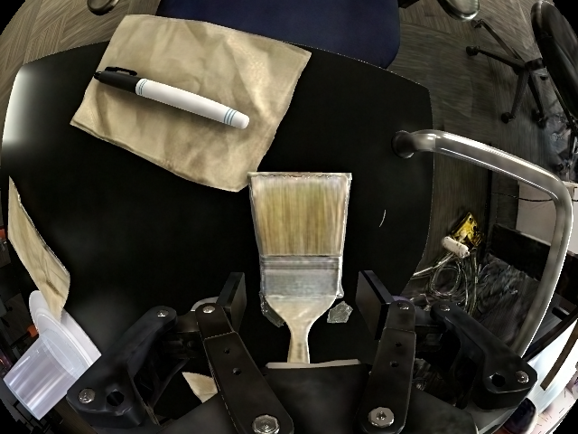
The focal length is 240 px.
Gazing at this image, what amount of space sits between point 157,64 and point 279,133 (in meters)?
0.105

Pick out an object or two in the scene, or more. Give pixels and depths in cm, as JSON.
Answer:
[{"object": "clear plastic cup", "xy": [71, 364], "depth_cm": 16.6}, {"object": "black chair", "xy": [511, 116], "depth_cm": 69.4}, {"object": "beige napkin", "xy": [30, 239], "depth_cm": 15.5}, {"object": "paint brush", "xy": [314, 206], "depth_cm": 13.8}, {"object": "marker pen", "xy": [214, 109], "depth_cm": 12.3}]

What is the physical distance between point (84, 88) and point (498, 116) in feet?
4.730

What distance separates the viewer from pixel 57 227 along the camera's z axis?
0.156m

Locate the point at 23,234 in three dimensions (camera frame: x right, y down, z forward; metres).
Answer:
(-0.336, 0.022, 0.157)

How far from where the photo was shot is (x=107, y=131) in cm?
13.2

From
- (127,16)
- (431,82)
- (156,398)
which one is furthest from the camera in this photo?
(431,82)

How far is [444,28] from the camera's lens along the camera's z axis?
68.2 centimetres

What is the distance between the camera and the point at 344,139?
5.53 inches

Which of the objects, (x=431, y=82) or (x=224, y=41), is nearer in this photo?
(x=224, y=41)

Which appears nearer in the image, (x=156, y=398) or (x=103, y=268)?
(x=156, y=398)

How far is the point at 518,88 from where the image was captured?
0.623m

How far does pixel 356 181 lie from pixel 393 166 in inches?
1.11

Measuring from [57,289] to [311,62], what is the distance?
13.28 inches

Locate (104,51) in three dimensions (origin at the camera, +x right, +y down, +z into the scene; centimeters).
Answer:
(-15.9, -14.2, 12.2)

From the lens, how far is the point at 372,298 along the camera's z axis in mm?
105

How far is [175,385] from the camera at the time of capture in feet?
0.635

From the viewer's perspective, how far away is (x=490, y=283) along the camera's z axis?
95.8 centimetres
